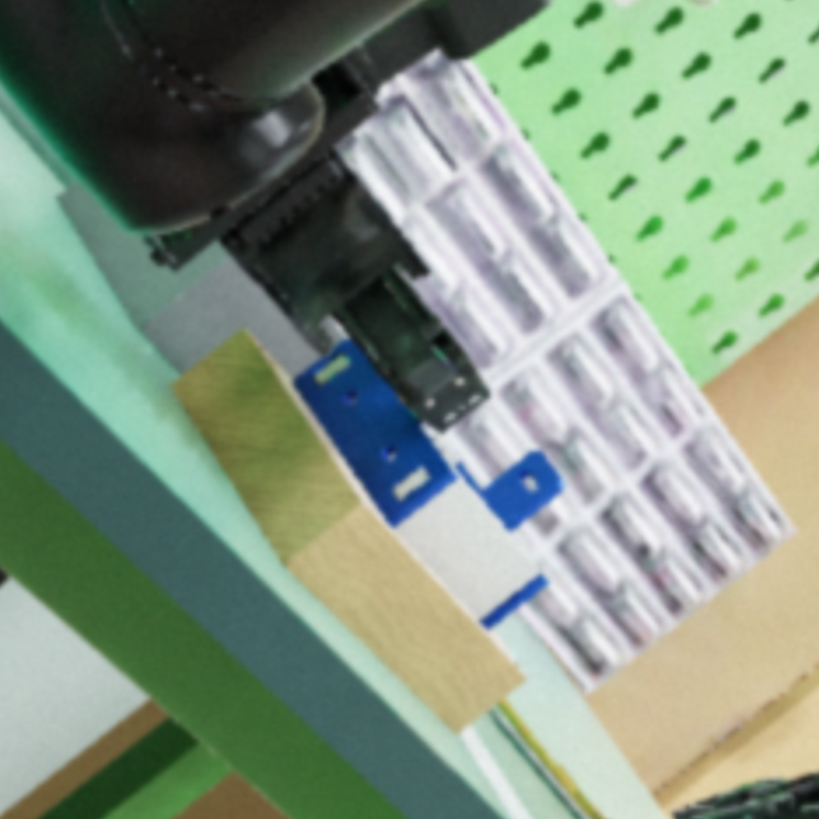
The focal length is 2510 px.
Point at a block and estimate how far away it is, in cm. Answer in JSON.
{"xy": [215, 393], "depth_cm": 104.1}
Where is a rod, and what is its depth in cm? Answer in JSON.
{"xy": [575, 810], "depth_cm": 127.6}
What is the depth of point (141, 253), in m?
1.110
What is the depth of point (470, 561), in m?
1.054
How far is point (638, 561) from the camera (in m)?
2.016
